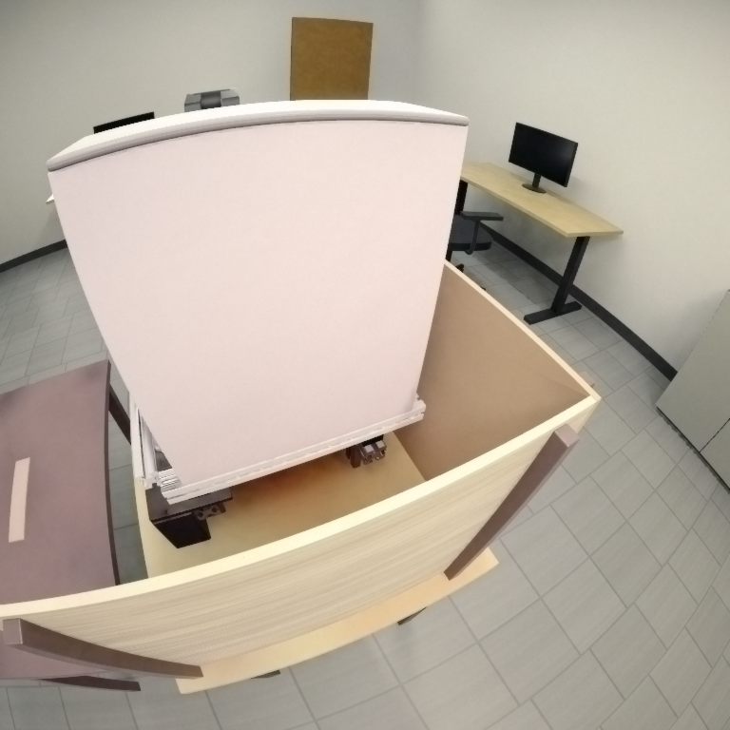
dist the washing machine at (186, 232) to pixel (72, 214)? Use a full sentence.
Measured in 3D, the distance from the washing machine at (186, 232) to pixel (72, 214) is 9.9cm.

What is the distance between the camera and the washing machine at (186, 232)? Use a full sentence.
The washing machine at (186, 232) appears at a camera distance of 27.2cm.

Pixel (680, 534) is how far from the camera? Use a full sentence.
Pixel (680, 534) is at a depth of 126.2cm.

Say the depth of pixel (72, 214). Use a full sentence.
From the lens, pixel (72, 214) is about 21.2cm away.

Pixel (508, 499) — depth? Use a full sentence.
Pixel (508, 499) has a depth from the camera of 36.8cm.

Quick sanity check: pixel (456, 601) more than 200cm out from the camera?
Nope

